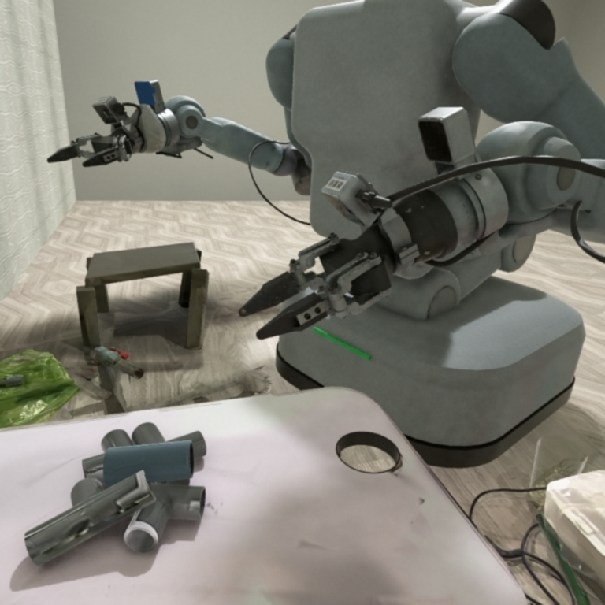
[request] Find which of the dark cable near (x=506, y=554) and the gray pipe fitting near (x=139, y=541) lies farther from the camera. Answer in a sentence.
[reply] The more distant is the dark cable.
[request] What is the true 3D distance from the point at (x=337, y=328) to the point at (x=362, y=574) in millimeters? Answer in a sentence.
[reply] That's roughly 573 mm.
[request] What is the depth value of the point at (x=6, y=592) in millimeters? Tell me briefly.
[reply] Around 399 mm.
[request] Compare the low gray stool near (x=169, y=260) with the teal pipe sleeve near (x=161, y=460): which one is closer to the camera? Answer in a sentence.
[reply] Pretty sure it's the teal pipe sleeve.
